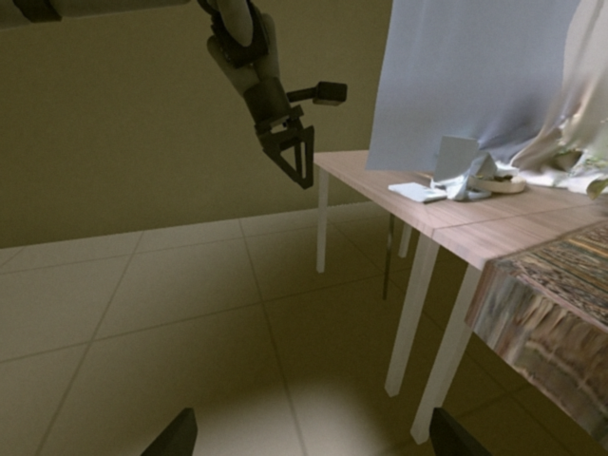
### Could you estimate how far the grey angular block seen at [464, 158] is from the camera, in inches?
27 in.

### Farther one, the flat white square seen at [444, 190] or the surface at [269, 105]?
The flat white square seen at [444, 190].

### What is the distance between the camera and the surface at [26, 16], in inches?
8 in.

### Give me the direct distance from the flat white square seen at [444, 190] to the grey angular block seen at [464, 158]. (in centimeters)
10 cm.

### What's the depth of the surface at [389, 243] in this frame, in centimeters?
126 cm.

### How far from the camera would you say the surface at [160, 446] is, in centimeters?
8 cm.

